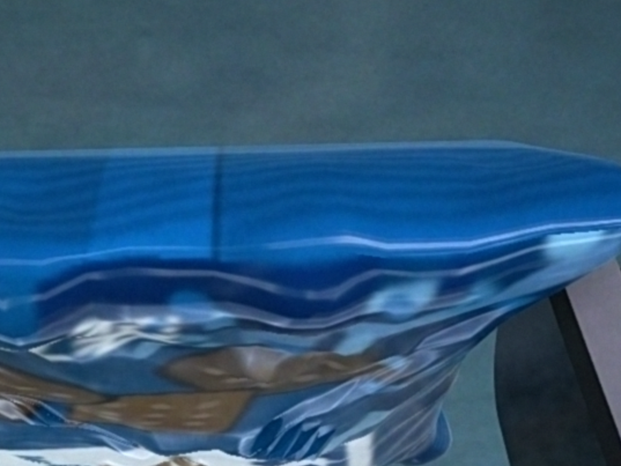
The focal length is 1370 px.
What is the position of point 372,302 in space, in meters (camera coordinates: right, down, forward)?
(0.004, 0.004, 0.088)

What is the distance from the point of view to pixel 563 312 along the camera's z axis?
0.106m

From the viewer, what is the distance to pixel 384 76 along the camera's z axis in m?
0.268

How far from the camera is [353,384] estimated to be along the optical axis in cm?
11.2

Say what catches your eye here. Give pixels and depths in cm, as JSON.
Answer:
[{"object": "blue snack packet", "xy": [212, 296], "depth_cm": 8.8}]

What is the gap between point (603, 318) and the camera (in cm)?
10.6

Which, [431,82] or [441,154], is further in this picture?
[431,82]

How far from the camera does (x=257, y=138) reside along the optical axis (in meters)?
0.282

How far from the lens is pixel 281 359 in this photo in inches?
3.97

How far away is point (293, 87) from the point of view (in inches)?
10.62

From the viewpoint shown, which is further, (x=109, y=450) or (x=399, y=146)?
(x=109, y=450)

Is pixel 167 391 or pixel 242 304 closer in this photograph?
pixel 242 304

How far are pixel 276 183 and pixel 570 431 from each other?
0.097 ft

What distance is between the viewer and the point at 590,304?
0.107 m

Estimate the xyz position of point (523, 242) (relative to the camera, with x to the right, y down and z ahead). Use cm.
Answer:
(1.3, 0.1, 8.6)

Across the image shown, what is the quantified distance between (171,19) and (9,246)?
17.2 centimetres

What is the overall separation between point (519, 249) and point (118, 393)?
0.128 feet
